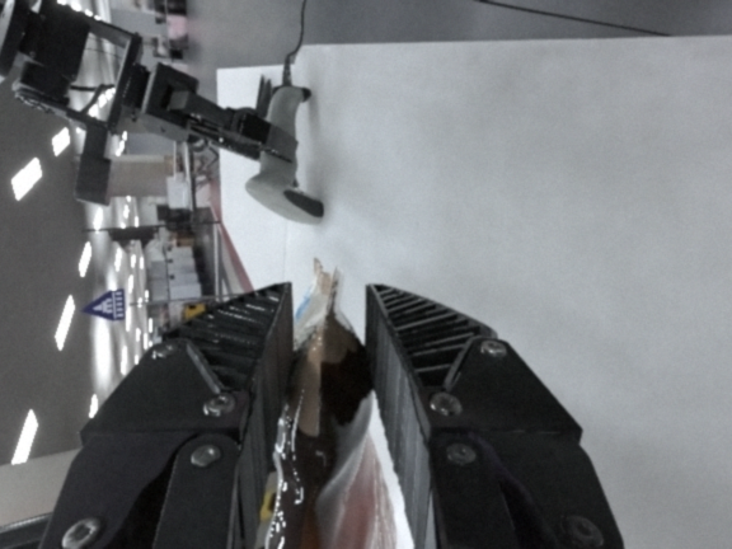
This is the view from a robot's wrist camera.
In this image, the depth of the light grey handheld scanner at [278, 191] is roughly 443 millimeters.
Comparing pixel [125, 37] with pixel [568, 306], the nearer to the camera is pixel [568, 306].
A straight line from pixel [483, 253] to the light grey handheld scanner at [278, 191] would be 272 millimeters long.
Pixel [695, 514] has a depth from the camera of 166 millimeters.
The camera is separated from pixel [483, 253] by 252 millimeters.
The depth of pixel [193, 367] is 73 millimeters.
